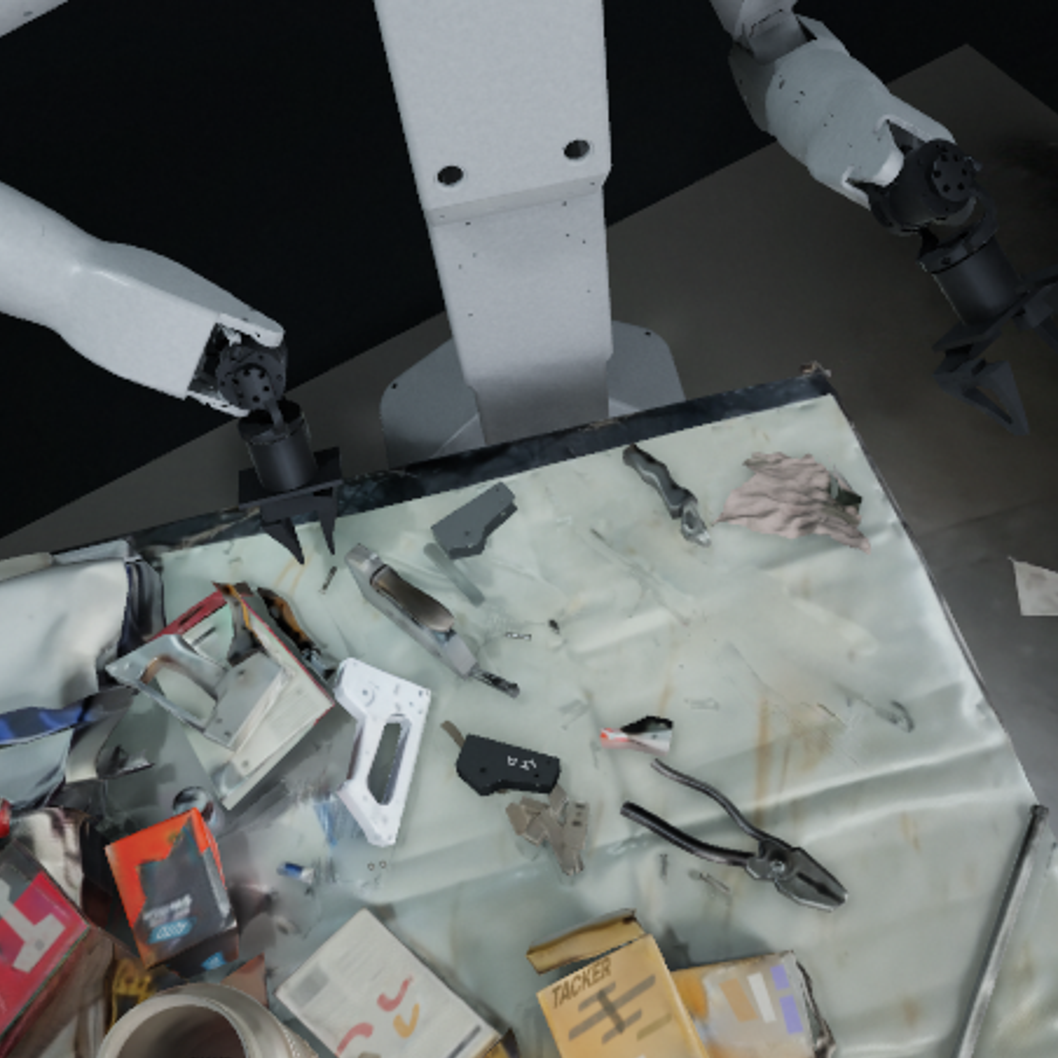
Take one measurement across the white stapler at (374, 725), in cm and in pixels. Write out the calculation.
Actual size ≈ 14.0 cm
Opposite edges: (353, 815), (387, 672)
Size in the image = √((387 − 353)² + (815 − 672)²) = 147 px
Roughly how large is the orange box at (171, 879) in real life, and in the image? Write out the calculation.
Actual size ≈ 14.0 cm
Opposite edges: (154, 826), (203, 973)
Size in the image = √((203 − 154)² + (973 − 826)²) = 155 px
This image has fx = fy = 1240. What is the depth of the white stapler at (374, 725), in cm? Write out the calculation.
Distance from the camera = focal length × actual size / size in the image = 1240 × 14.0 / 147 = 118.1 cm
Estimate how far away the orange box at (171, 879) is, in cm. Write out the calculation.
Distance from the camera = focal length × actual size / size in the image = 1240 × 14.0 / 155 = 112.0 cm
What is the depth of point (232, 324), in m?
1.104
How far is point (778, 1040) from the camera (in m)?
1.020
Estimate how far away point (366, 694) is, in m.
1.185
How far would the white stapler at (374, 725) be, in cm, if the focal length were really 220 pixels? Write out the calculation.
Distance from the camera = focal length × actual size / size in the image = 220 × 14.0 / 147 = 21.0 cm
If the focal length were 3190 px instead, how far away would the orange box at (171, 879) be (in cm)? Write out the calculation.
Distance from the camera = focal length × actual size / size in the image = 3190 × 14.0 / 155 = 288.1 cm
